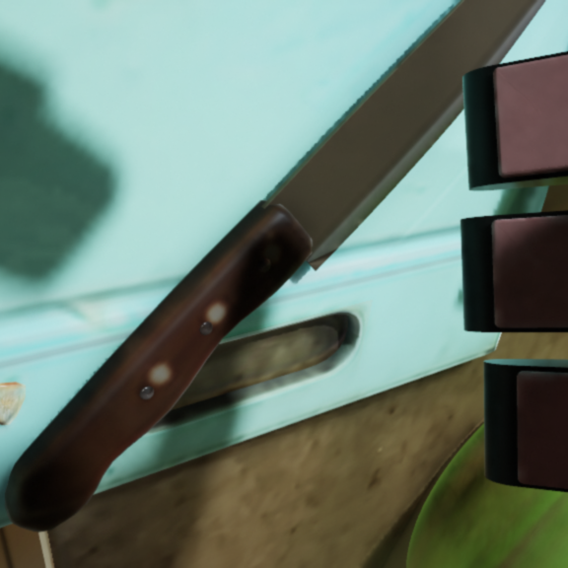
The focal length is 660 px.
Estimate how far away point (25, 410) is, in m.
0.20
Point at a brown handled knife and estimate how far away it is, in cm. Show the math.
Pixel: (272, 236)
Edges: (239, 221), (292, 274)
Apparent size = √((292 - 239)² + (274 - 221)²) = 75 px
Real size ≈ 2.5 cm
Depth = focal length · real size / apparent size = 660 · 2.5 / 75 = 22.0 cm
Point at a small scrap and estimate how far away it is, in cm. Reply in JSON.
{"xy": [7, 403], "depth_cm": 19.6}
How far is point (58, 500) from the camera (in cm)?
20.6
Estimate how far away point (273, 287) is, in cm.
21.6
